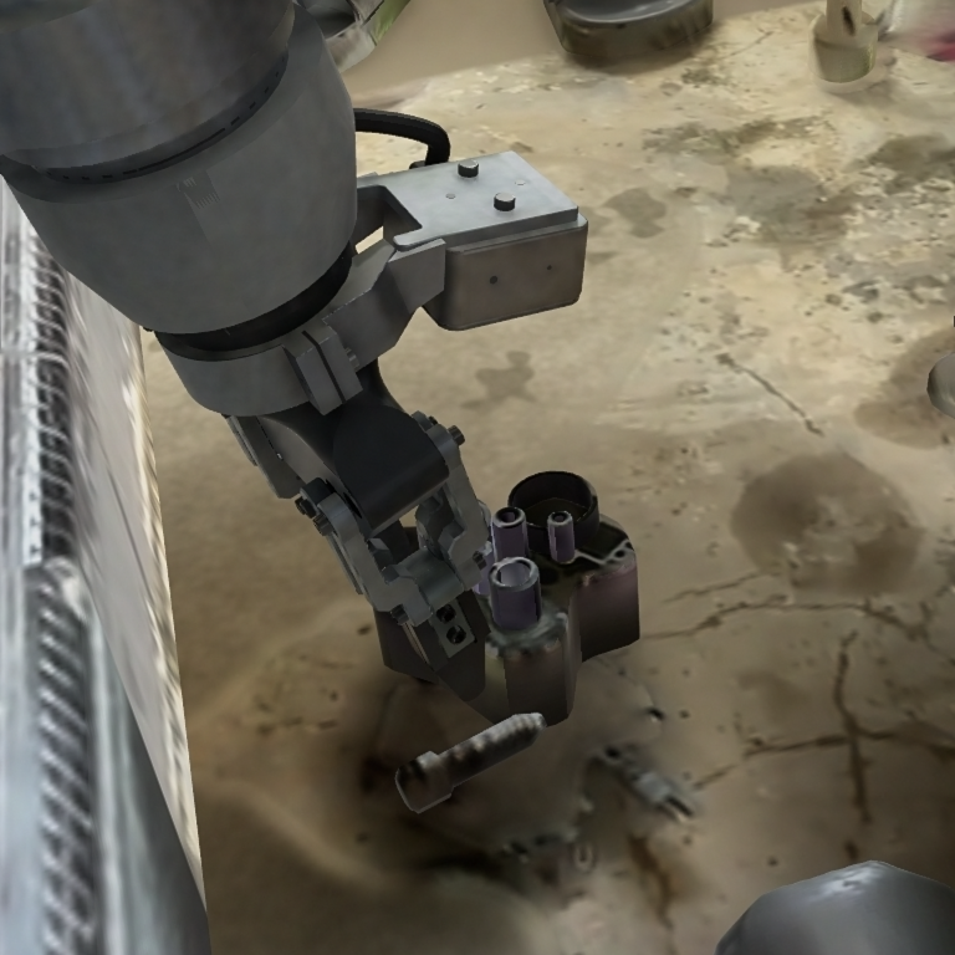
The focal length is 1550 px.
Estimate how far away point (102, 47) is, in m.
0.288
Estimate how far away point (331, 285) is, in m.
0.362
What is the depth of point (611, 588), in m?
0.573
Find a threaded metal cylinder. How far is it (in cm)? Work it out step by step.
Pixel: (500, 744)
Opposite edges: (400, 794), (544, 718)
Span in the image = sqrt((544 - 400)^2 + (794 - 718)^2) = 163 px
Physical span ≈ 5.5 cm
Distance = focal length * physical span / span in the image = 1550 * 5.5 / 163 = 52.3 cm
